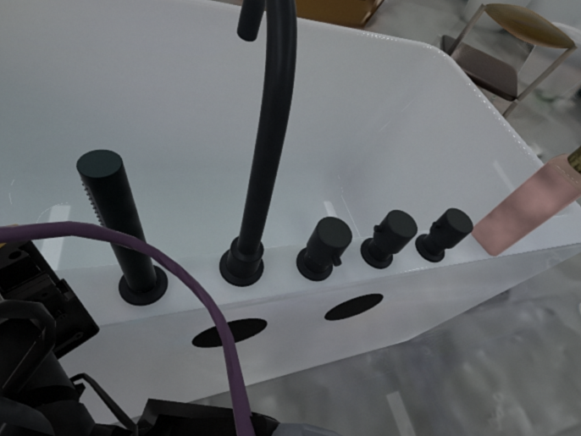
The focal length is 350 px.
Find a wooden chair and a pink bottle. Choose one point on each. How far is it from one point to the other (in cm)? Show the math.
Wooden chair: pixel (471, 60), depth ≈ 156.5 cm
Pink bottle: pixel (497, 227), depth ≈ 56.2 cm
Difference across the image ≈ 80.7 cm
Depth difference = 156.5 - 56.2 = 100.3 cm
Straight-line distance = sqrt(difference across the image^2 + depth difference^2) = sqrt(80.7^2 + 100.3^2) = 128.7 cm
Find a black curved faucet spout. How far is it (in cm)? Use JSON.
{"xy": [276, 89], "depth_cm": 27.3}
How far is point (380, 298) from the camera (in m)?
0.577
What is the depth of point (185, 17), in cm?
79.7
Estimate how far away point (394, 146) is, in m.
1.143
